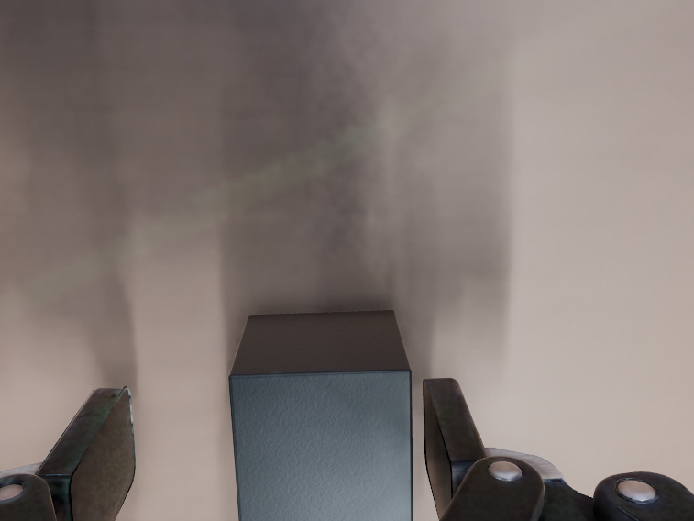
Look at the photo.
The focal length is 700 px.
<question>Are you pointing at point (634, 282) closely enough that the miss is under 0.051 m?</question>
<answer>no</answer>
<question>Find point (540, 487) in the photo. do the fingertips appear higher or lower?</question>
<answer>higher</answer>
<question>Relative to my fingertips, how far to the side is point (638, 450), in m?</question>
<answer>right: 0.088 m</answer>
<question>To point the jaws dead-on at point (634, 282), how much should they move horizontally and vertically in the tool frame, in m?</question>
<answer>right: 0.083 m; up: 0.029 m</answer>
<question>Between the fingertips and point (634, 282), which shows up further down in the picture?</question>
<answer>the fingertips</answer>
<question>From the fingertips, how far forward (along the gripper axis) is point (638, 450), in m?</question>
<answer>0.012 m</answer>
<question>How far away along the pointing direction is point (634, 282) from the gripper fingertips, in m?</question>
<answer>0.012 m</answer>
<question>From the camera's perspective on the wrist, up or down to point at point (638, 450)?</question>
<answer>down</answer>
